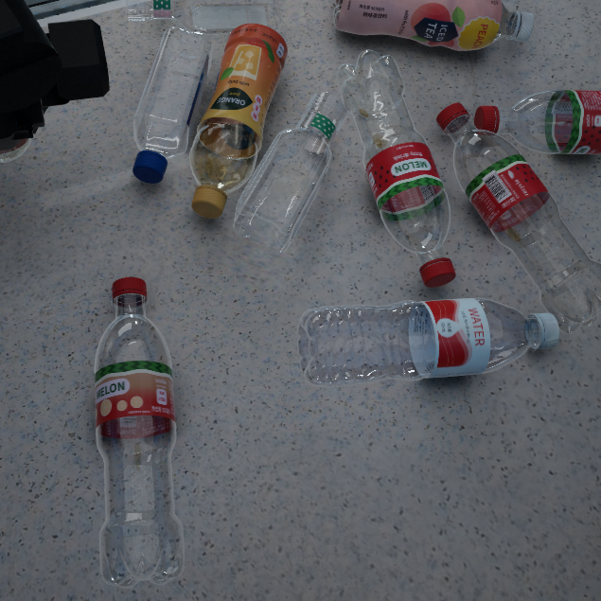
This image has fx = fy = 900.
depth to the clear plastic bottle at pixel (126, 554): 0.638 meters
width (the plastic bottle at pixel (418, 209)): 0.062 meters
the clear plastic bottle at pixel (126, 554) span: 0.231 meters
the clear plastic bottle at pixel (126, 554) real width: 0.061 meters
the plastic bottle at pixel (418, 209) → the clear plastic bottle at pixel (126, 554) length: 0.379 meters
